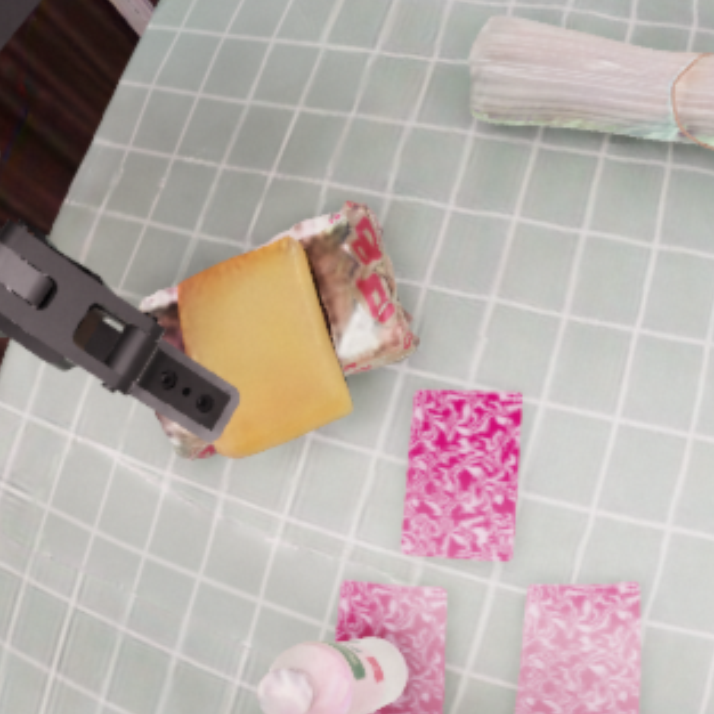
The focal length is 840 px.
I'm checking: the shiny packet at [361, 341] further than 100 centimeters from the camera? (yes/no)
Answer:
no
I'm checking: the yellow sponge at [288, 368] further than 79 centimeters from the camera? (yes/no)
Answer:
no
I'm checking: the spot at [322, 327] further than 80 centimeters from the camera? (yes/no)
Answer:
no
